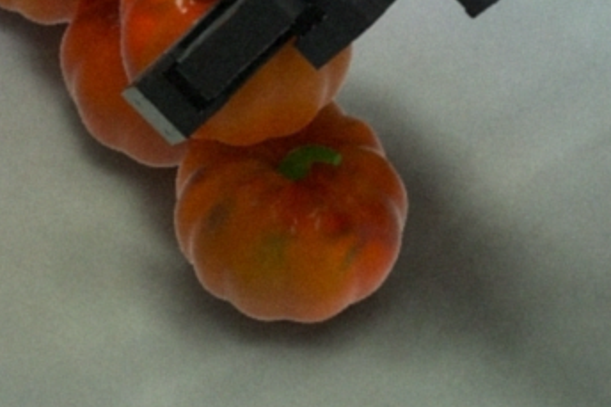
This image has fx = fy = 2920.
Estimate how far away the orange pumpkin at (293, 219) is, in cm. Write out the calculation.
Real span ≈ 8.6 cm
Edge pixels: (182, 253), (404, 187)
Apparent span = √((404 - 182)² + (253 - 187)²) = 232 px
Distance from the camera = focal length × real span / apparent span = 2920 × 8.6 / 232 = 108.2 cm
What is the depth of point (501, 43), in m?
1.195
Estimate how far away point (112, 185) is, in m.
1.141
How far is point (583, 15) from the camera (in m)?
1.206
